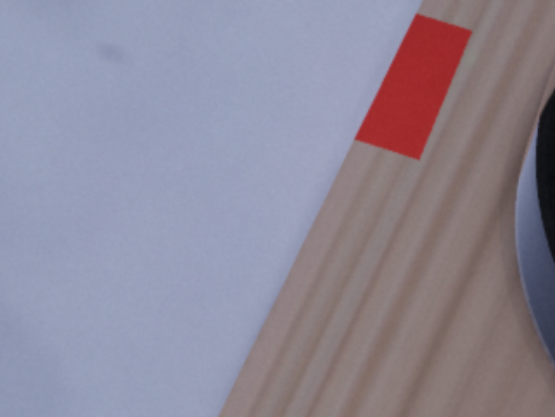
the spot at <258, 96> depth estimate (cm) ... 54.2
point-to-point distance the spot at <258, 96>–the spot at <357, 206> (cm) ... 1.9
the spot at <66, 230> camera distance (cm) ... 52.9
distance camera to the spot at <357, 206> (cm) ... 53.7
